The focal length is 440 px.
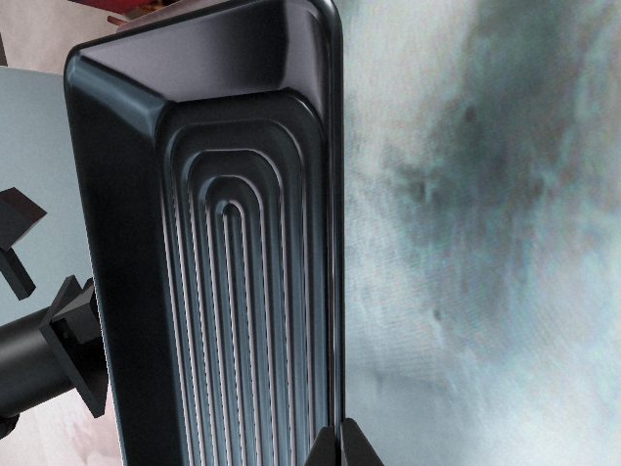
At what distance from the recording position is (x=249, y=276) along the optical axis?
0.13m

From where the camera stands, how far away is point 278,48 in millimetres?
105

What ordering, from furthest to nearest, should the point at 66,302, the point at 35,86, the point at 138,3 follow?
the point at 138,3
the point at 35,86
the point at 66,302

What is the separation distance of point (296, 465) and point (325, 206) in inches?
3.28

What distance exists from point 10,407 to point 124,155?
0.21 metres

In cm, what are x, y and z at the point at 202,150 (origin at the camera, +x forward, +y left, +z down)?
(13.6, 3.3, -2.4)

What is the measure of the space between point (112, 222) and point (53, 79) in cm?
92.3

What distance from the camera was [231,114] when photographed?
127 mm

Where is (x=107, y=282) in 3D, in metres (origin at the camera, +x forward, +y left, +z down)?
(0.152, 0.070, 0.017)

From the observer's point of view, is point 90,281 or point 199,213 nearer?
point 199,213

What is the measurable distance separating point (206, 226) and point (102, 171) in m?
0.04

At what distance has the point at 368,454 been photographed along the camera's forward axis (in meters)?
0.08

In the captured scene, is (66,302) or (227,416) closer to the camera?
(227,416)

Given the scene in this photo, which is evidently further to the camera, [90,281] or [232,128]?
[90,281]

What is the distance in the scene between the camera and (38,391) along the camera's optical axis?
268mm

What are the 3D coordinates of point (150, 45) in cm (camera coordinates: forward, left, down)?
(11.9, 4.2, -4.8)

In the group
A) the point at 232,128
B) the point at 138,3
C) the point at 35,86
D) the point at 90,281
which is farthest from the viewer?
the point at 138,3

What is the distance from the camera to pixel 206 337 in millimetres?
150

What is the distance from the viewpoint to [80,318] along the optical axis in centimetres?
24.9

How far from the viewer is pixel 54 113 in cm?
90.4

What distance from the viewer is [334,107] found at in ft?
0.28

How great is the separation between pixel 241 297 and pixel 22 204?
0.20m

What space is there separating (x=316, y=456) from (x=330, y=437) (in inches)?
0.40
